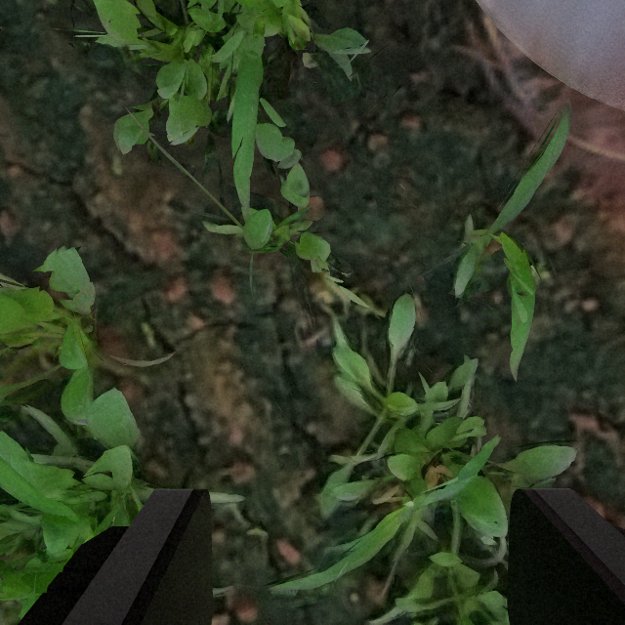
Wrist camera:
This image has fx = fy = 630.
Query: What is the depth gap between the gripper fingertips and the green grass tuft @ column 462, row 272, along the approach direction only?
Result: about 21.0 centimeters
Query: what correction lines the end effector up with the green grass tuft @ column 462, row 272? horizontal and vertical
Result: right: 6.2 centimeters; up: 3.0 centimeters
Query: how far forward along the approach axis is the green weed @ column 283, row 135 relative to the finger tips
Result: about 24.0 centimeters
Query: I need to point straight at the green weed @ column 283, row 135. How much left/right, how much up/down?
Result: left: 2.1 centimeters; up: 9.6 centimeters
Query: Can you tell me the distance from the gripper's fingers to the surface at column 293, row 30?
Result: about 26.6 centimeters
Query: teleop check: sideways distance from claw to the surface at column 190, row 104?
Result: left: 6.0 centimeters
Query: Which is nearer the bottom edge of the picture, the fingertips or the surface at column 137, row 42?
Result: the fingertips
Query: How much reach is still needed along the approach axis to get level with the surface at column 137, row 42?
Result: about 21.9 centimeters
